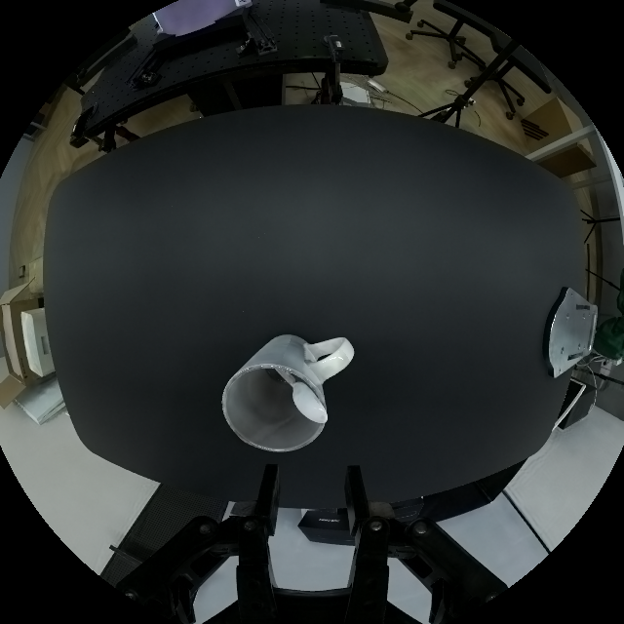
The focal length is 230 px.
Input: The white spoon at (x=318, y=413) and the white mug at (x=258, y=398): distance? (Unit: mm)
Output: around 97mm
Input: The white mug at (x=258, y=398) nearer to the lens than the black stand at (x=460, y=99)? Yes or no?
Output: yes
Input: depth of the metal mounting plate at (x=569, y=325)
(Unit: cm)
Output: around 27.0cm
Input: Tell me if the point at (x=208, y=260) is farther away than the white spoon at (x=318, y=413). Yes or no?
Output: yes
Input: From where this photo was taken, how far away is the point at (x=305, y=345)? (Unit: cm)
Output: around 25.9cm
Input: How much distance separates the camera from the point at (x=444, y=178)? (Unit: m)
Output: around 0.261m
